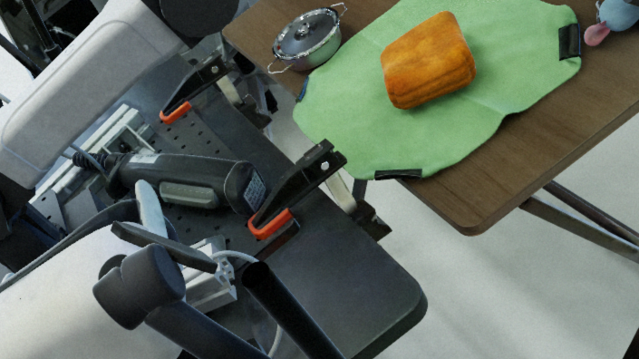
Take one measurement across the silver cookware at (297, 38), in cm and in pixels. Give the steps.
Actual size ≈ 9.9 cm
Edge pixels: (275, 53), (338, 12)
Apparent size = √((338 - 275)² + (53 - 12)²) = 75 px
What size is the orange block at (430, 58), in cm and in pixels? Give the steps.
Actual size ≈ 9.2 cm
Edge pixels: (383, 78), (466, 43)
Apparent size = √((466 - 383)² + (78 - 43)²) = 90 px
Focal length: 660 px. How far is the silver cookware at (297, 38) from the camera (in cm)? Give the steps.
Depth = focal length · actual size / apparent size = 660 · 9.9 / 75 = 87.1 cm
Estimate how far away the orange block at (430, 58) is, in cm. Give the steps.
Depth = focal length · actual size / apparent size = 660 · 9.2 / 90 = 67.5 cm
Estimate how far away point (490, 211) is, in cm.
60.7
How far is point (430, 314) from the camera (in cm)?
137.8
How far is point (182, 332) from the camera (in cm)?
32.2
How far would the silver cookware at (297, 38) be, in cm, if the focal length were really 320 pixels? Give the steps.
Depth = focal length · actual size / apparent size = 320 · 9.9 / 75 = 42.2 cm
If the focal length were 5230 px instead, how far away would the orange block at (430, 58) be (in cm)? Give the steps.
Depth = focal length · actual size / apparent size = 5230 · 9.2 / 90 = 534.6 cm
